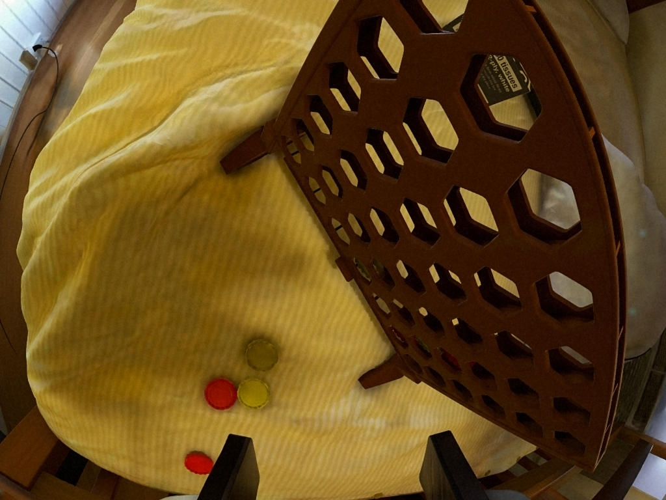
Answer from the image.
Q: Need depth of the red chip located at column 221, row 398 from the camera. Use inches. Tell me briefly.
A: Roughly 9.4 inches from the viewpoint.
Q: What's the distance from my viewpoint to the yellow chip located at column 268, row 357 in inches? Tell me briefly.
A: Somewhere near 10.2 inches.
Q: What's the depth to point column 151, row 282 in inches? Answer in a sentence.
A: It's roughly 8.2 inches from the lens.
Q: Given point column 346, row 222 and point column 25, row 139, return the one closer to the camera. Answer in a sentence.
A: Point column 346, row 222 is closest.
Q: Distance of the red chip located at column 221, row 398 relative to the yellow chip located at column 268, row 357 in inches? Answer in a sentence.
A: It's about 2.4 inches.
